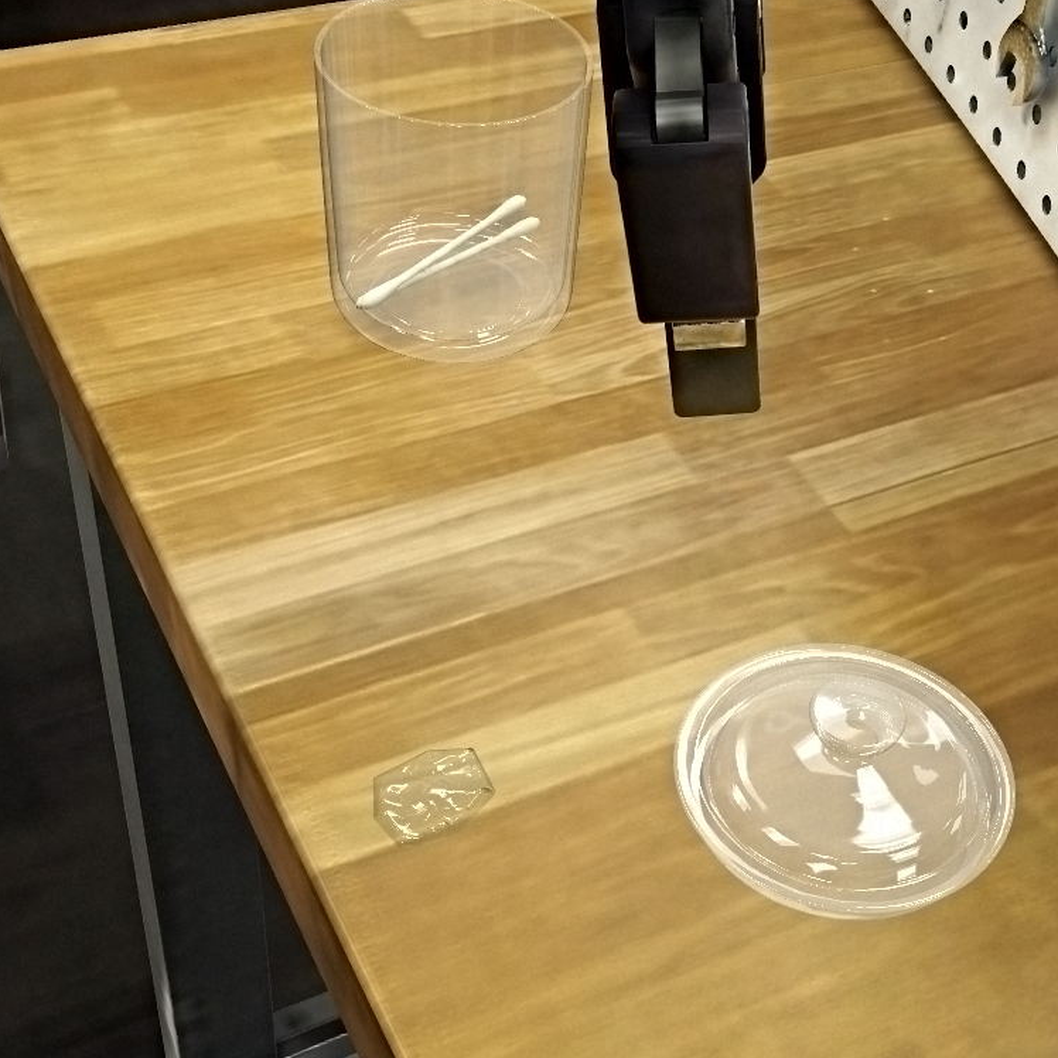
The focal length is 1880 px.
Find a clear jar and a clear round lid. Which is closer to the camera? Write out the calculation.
Clear jar: at (495, 149), depth ≈ 57.7 cm
Clear round lid: at (901, 756), depth ≈ 50.2 cm
Depths: 50.2 < 57.7
Answer: clear round lid
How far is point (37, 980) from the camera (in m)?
1.26
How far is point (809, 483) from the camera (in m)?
0.61
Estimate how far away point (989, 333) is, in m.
0.69
